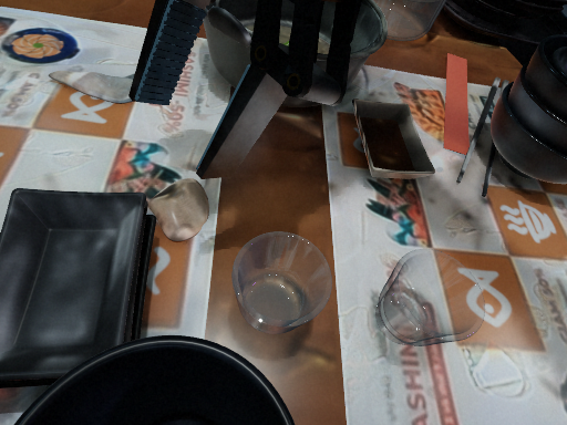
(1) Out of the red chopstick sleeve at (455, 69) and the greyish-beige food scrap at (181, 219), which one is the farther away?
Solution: red chopstick sleeve
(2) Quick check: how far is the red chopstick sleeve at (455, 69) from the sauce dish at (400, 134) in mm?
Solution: 186
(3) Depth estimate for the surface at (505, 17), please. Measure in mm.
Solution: 534
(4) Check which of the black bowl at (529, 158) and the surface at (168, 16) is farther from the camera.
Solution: black bowl at (529, 158)
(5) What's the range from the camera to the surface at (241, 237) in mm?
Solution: 256
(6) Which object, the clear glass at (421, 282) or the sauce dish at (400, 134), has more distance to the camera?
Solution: sauce dish
